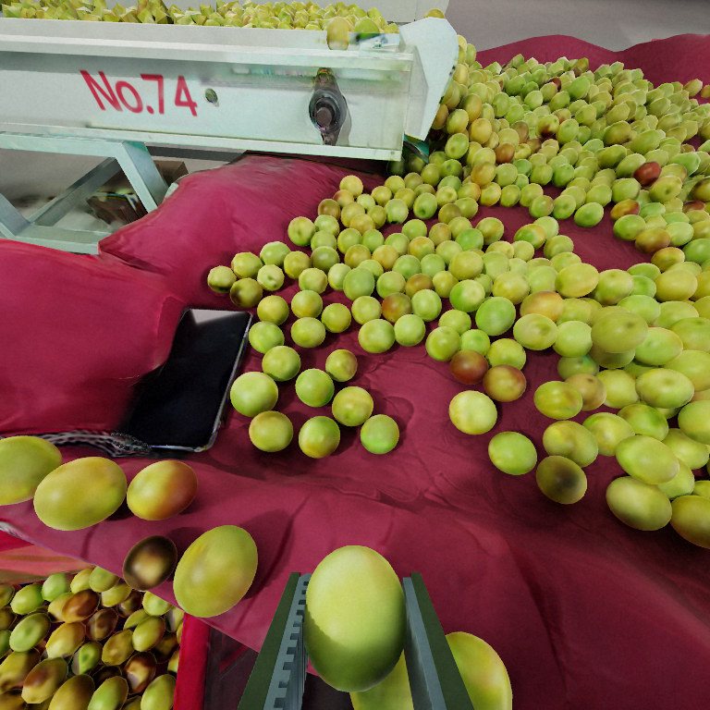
I'd like the distance from the camera to the yellow-green fruit @ [366, 617].
A) 3.6 cm
B) 13.1 cm
C) 5.5 cm
D) 8.5 cm
Answer: D
Of the point at [352, 531] and the point at [334, 556], which lies nearer to the camera?
A) the point at [334, 556]
B) the point at [352, 531]
Answer: A
Is the point at [465, 182] in excess of 100 cm from the lens?
A) No
B) Yes
Answer: A
